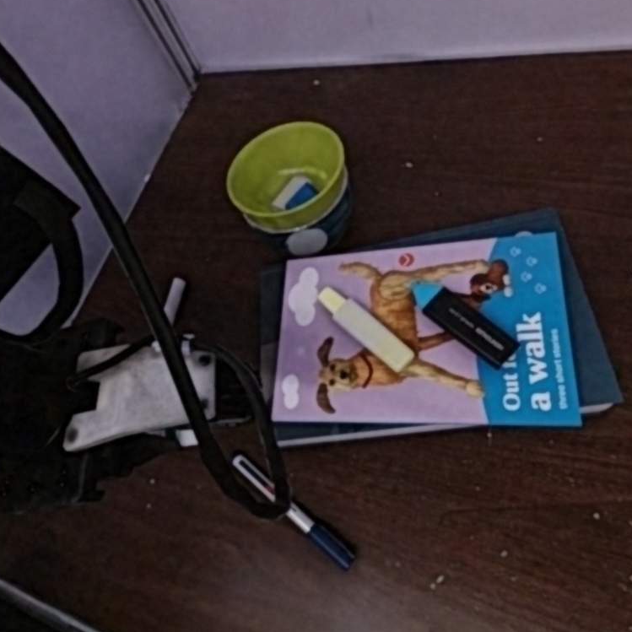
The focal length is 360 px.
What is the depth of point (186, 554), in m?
0.315
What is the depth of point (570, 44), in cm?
44.1
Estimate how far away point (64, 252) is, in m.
0.137
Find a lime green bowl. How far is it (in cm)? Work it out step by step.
Location: (320, 146)
Edge pixels: (248, 216), (333, 131)
Size in the image = √((333 - 248)² + (216 - 131)²) = 120 px
Actual size ≈ 11.5 cm
Depth = focal length · actual size / size in the image = 360 · 11.5 / 120 = 34.5 cm
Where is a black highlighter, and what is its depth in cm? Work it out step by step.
Location: (463, 327)
Edge pixels: (410, 282), (510, 358)
Size in the image = √((510 - 410)² + (358 - 282)²) = 126 px
Actual size ≈ 9.8 cm
Depth = focal length · actual size / size in the image = 360 · 9.8 / 126 = 28.0 cm
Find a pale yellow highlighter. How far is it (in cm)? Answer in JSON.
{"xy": [372, 333], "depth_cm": 28.5}
